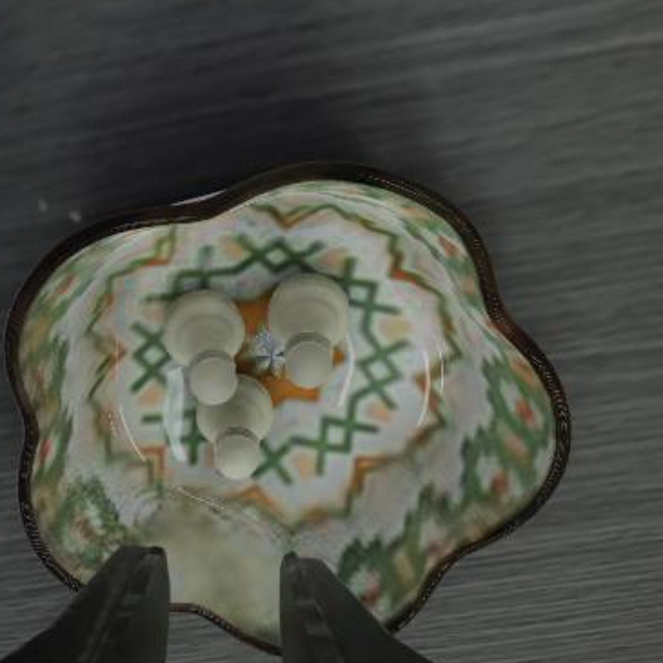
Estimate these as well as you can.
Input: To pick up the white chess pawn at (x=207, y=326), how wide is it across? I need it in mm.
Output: approximately 15 mm
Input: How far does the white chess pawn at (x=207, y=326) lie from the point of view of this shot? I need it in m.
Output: approximately 0.181 m
